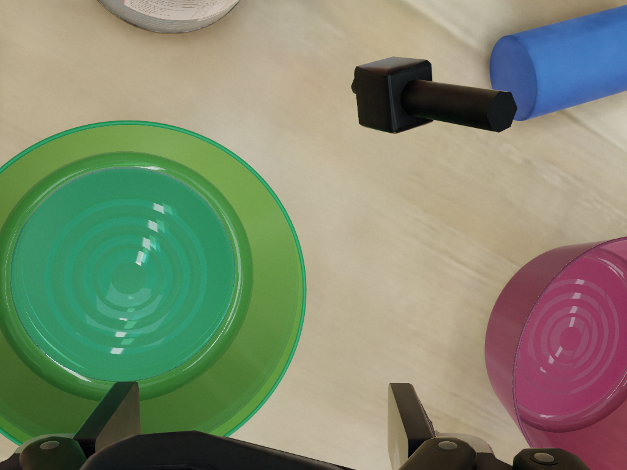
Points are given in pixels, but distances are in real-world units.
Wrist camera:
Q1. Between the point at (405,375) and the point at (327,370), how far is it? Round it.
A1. Roughly 4 centimetres in a straight line.

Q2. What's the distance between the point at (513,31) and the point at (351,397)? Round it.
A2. Just about 19 centimetres.

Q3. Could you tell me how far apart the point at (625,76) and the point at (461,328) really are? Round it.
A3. About 14 centimetres.

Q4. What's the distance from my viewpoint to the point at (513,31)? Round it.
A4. About 33 centimetres.

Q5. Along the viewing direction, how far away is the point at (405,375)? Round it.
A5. Looks like 34 centimetres.

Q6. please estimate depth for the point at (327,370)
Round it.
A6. Somewhere near 33 centimetres.

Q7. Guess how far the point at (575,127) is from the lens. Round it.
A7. That's 35 centimetres.

